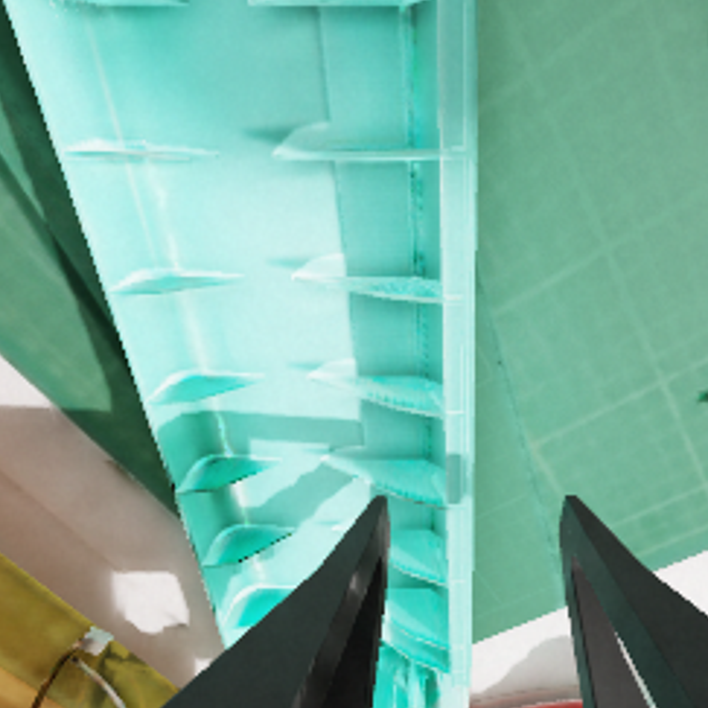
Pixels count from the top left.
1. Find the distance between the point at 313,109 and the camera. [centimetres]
14.6 cm.
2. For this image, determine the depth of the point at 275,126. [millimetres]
150 mm from the camera.
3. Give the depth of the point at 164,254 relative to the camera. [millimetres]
Roughly 168 mm from the viewpoint.
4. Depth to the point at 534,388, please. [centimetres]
Roughly 15.8 cm from the viewpoint.
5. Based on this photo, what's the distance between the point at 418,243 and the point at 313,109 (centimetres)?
That's roughly 4.2 cm.
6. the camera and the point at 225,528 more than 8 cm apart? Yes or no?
Yes
